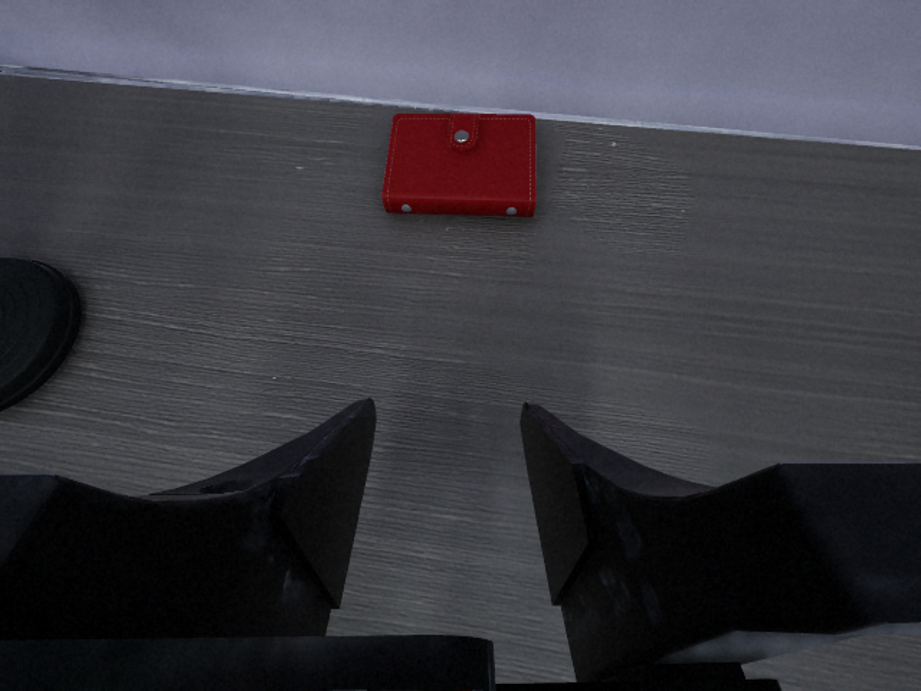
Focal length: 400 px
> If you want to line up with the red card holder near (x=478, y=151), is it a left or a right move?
Right
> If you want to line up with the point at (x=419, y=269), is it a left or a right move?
Left
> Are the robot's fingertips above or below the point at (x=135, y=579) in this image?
Above
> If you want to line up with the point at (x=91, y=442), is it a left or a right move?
Left
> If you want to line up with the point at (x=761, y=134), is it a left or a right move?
Right
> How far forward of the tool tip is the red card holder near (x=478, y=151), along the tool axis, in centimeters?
20.9 cm
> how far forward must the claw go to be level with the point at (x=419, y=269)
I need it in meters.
0.143 m
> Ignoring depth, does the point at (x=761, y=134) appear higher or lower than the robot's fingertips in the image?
Higher
